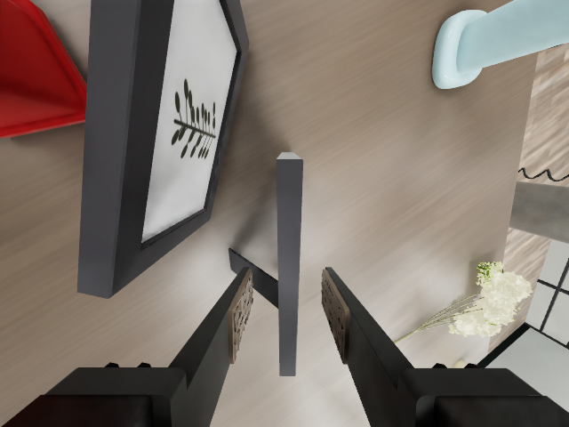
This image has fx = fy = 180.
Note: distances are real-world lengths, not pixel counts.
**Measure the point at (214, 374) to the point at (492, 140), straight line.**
~451 mm

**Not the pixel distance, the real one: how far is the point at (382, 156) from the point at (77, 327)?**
~370 mm

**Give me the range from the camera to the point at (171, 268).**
~184 mm

